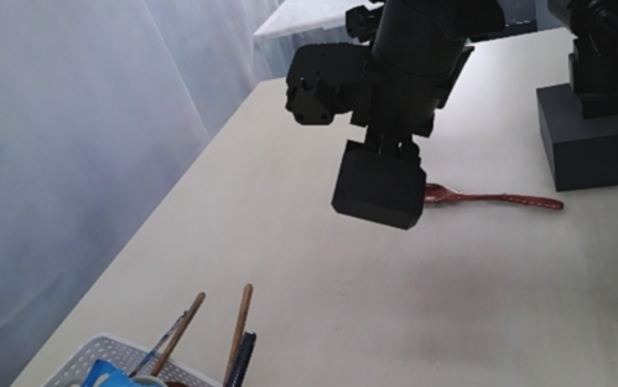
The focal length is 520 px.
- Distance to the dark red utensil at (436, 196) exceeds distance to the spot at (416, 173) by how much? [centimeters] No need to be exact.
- Roughly 32 centimetres
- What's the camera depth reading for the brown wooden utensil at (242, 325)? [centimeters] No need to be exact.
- Roughly 43 centimetres
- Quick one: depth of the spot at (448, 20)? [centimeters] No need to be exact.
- Roughly 28 centimetres
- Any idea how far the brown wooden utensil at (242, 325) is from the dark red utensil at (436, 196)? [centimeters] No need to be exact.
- Roughly 36 centimetres
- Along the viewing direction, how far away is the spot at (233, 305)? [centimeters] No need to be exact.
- Roughly 64 centimetres
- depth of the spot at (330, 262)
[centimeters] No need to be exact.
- Roughly 65 centimetres
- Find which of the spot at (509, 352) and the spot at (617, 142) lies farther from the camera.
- The spot at (617, 142)
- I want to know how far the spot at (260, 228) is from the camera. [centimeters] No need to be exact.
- Roughly 76 centimetres
